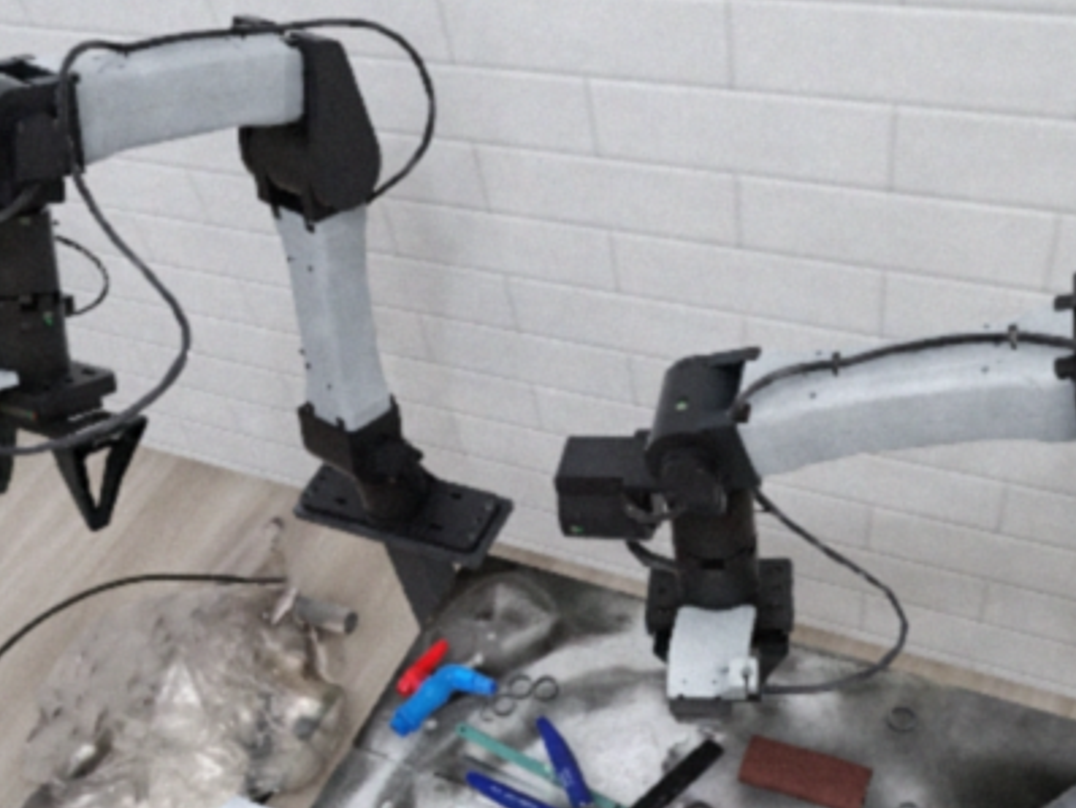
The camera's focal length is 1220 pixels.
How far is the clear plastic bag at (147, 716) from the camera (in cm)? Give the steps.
True size ≈ 37.1 cm
Edges: (22, 758), (322, 658)
Size in pixels = √((322 - 22)² + (758 - 658)²) = 316 px
Distance = focal length · true size / size in pixels = 1220 · 37.1 / 316 = 143.2 cm
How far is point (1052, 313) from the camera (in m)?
0.65
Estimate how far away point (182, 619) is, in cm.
149.3
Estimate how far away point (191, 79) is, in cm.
79.4
